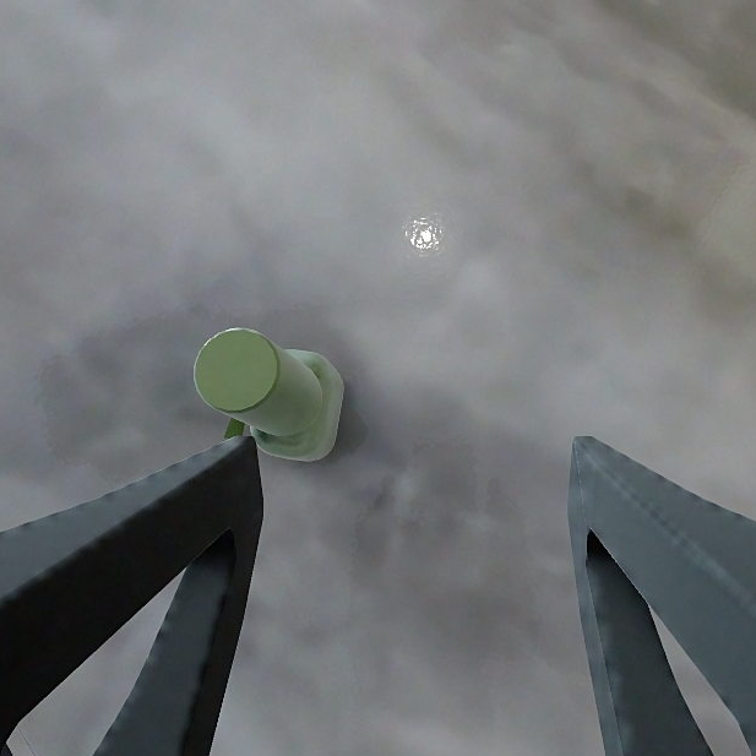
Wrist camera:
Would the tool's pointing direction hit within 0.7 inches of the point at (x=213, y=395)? no
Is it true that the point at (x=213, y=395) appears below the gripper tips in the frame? no
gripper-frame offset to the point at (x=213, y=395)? left 1.7 inches / down 0.4 inches / forward 1.6 inches
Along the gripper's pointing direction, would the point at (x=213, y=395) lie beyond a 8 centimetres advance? no
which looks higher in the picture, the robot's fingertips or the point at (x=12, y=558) the robot's fingertips
